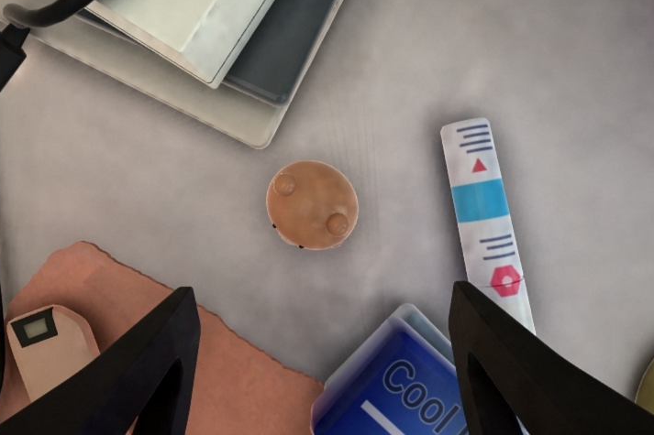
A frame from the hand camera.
Question: Quick sanity check: is the white tube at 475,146 closer than 3 centimeters to the end effector tips? Reply YES or NO.
Answer: NO.

Question: the point at 460,155 relative to the jaws, all three axes please
In cm, please.
Answer: Move the gripper 4.2 centimeters right, 1.1 centimeters up and 5.0 centimeters forward.

Question: How far away along the pointing direction is the point at 204,278 from the gripper fingertips, in cm?
Answer: 4.2 centimeters or so.

Question: how much distance between gripper fingers and the point at 59,151
In cm, please.
Answer: approx 11.2 centimeters

